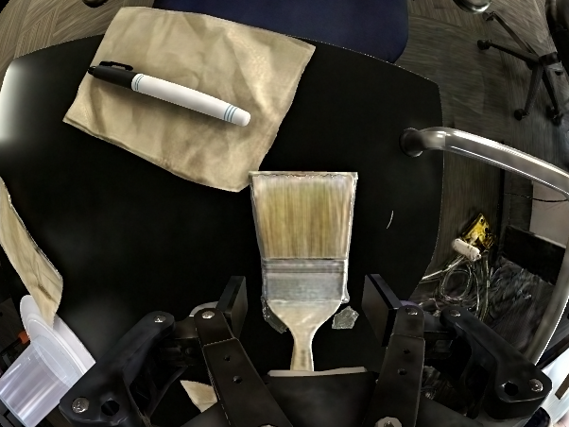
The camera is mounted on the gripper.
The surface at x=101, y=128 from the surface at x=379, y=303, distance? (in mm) It's about 208 mm.
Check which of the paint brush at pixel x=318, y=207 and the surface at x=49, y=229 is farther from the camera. Farther: the surface at x=49, y=229
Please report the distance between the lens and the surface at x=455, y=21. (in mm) It's about 676 mm away.
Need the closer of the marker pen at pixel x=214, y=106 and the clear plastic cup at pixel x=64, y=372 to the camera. The marker pen sits closer.
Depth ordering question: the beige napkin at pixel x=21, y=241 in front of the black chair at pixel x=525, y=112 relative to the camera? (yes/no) Yes.
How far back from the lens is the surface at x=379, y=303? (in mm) Maybe 103 mm.
